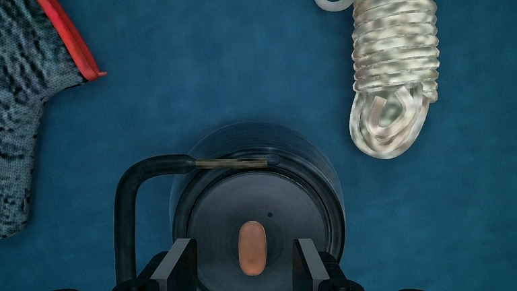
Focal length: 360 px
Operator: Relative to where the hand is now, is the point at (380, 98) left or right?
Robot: right
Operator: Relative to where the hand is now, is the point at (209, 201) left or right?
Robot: left
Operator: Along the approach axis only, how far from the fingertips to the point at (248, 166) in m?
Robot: 0.023
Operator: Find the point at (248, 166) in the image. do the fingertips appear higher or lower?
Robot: lower
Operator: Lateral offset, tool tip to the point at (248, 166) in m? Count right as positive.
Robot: 0.001
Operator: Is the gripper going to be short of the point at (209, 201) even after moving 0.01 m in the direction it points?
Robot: yes
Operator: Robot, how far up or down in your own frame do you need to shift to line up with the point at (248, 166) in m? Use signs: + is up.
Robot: 0.035
